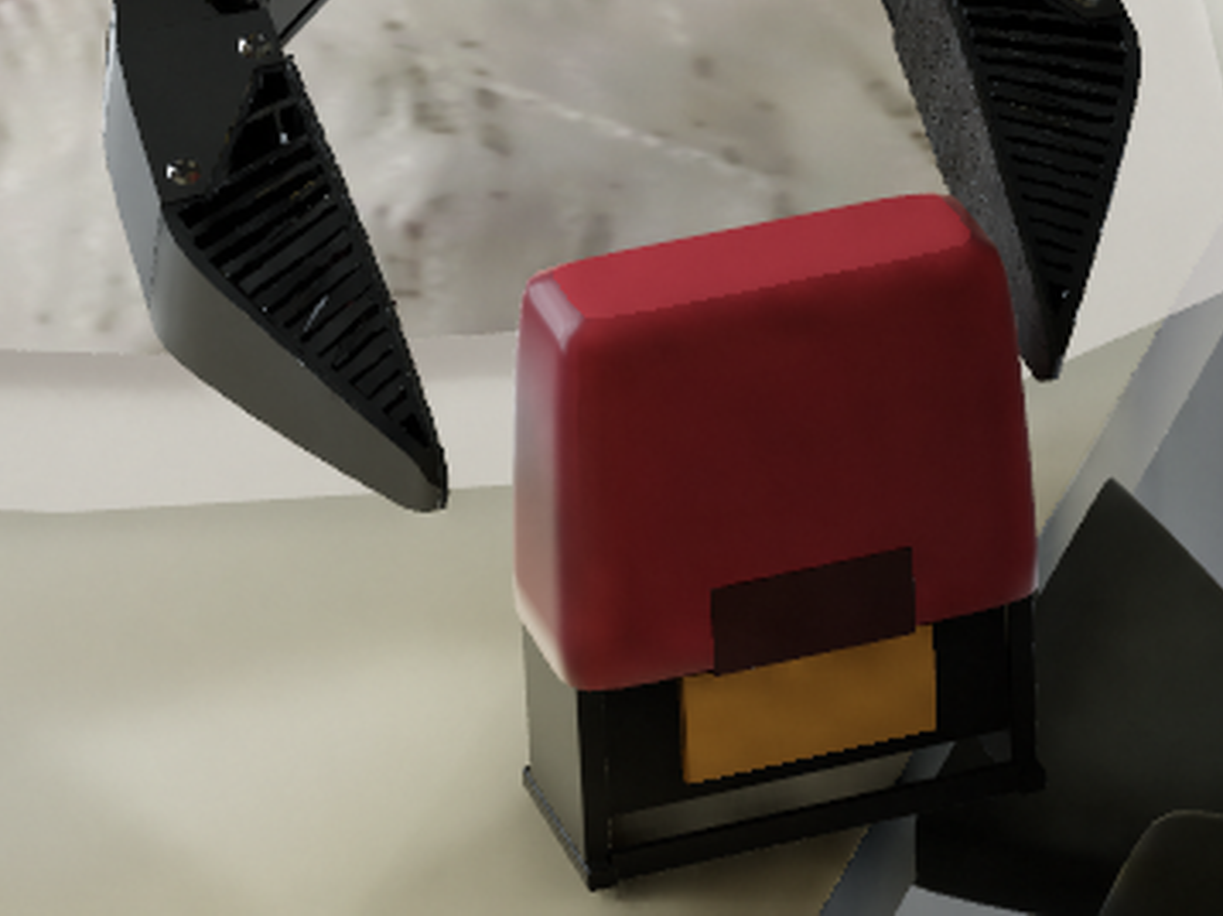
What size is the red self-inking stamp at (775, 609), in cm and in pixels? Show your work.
True size ≈ 9.1 cm
Endpoints: (736, 229), (800, 840)
Size in pixels = √((800 - 736)² + (840 - 229)²) = 614 px
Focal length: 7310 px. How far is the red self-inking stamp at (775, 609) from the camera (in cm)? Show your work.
Depth = focal length · true size / size in pixels = 7310 · 9.1 / 614 = 108.3 cm
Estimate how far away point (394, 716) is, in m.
1.083
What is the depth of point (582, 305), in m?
1.007
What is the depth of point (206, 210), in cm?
102.5
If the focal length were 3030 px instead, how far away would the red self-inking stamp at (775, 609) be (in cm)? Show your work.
Depth = focal length · true size / size in pixels = 3030 · 9.1 / 614 = 44.9 cm
